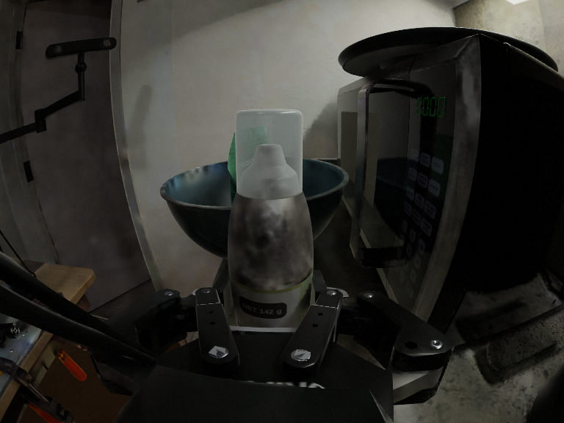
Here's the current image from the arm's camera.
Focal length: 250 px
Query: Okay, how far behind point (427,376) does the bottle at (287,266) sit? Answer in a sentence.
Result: The additional distance from the camera to the bottle at (287,266), beyond point (427,376), is 0.061 meters.
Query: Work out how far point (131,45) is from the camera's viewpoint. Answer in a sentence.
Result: Point (131,45) sits 0.501 meters from the camera.
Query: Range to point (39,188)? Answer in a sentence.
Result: Point (39,188) appears at a camera distance of 0.902 meters.
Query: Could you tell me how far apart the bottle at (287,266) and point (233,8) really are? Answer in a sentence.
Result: Measured in 3D, the distance from the bottle at (287,266) to point (233,8) is 0.657 meters.
